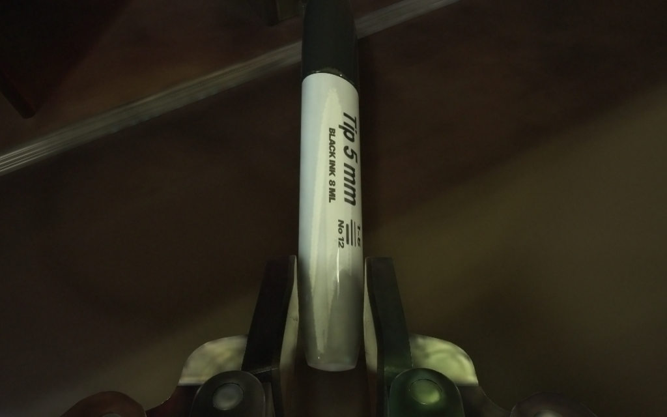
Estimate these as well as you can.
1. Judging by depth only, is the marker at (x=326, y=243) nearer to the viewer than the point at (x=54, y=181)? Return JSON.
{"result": true}
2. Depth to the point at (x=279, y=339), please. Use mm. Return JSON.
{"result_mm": 88}
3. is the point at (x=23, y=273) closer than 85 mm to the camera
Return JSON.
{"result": false}
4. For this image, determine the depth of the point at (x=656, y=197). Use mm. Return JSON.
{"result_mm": 170}
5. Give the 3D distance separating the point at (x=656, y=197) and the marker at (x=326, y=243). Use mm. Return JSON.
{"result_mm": 133}
